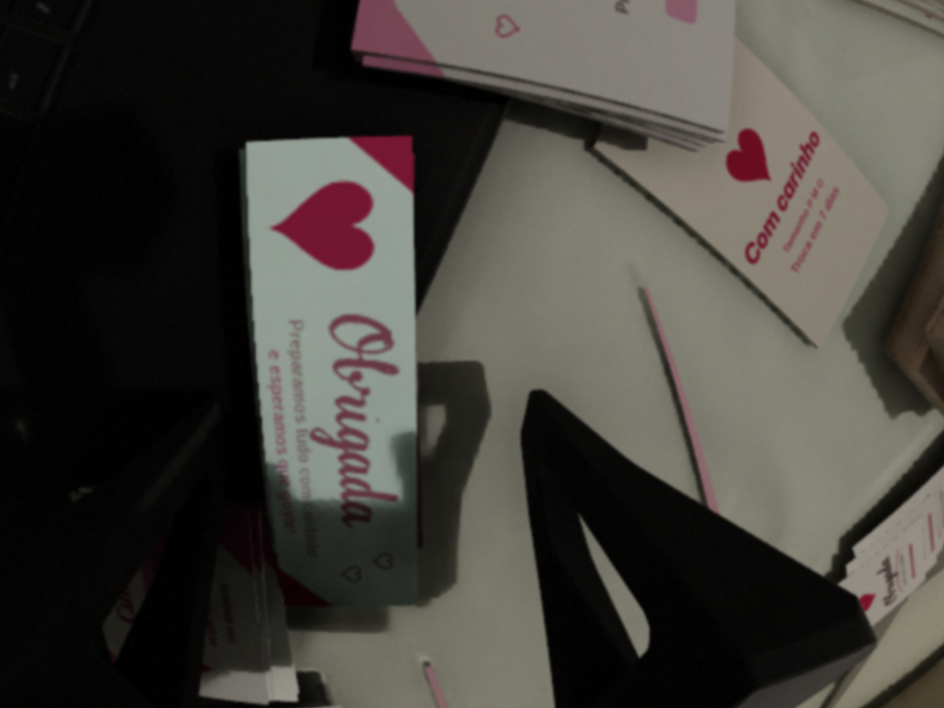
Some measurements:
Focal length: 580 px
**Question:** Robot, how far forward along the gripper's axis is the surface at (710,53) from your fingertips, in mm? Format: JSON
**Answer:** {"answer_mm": 15}

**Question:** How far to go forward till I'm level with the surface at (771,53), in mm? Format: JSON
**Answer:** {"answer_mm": 49}

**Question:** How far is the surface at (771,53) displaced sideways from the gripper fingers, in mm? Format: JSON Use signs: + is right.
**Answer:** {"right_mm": 103}

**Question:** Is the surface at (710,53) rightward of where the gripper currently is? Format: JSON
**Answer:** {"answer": true}

